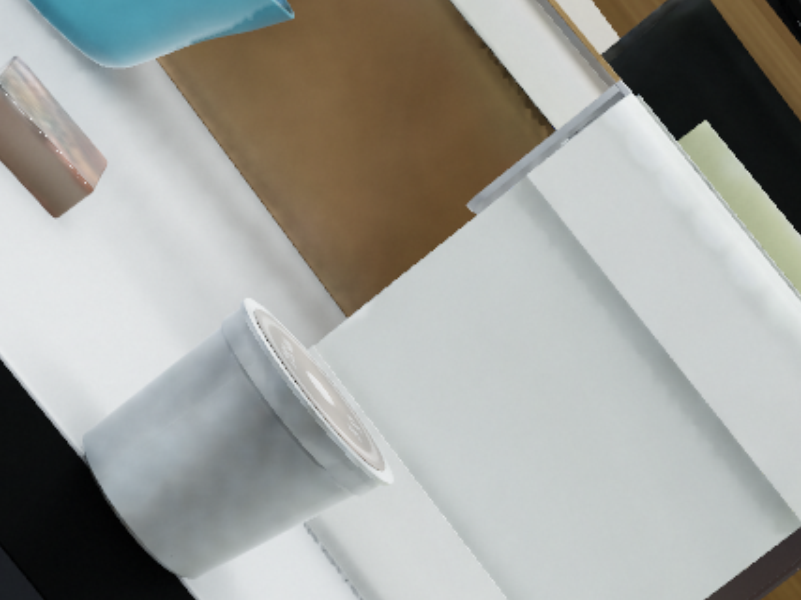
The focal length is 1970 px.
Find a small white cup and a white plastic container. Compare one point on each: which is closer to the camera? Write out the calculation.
Small white cup: pixel (211, 484), depth ≈ 38.3 cm
White plastic container: pixel (623, 490), depth ≈ 51.0 cm
Compare the depths: 38.3 < 51.0
Closer to the camera: small white cup
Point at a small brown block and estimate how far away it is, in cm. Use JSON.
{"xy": [70, 164], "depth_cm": 50.7}
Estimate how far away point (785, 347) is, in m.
0.502
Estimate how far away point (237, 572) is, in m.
0.436
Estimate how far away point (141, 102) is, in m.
0.779
